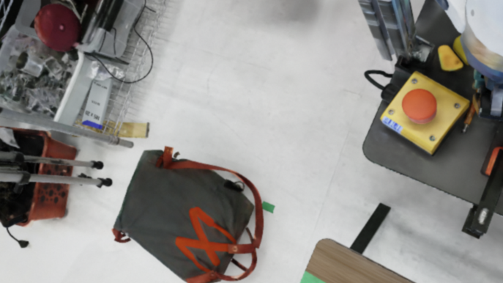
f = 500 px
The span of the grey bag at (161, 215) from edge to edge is 44 centimetres.
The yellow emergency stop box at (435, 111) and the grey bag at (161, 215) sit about 104 centimetres from each other.
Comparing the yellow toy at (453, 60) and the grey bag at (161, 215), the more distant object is the grey bag.
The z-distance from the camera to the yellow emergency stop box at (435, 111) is 58 centimetres.
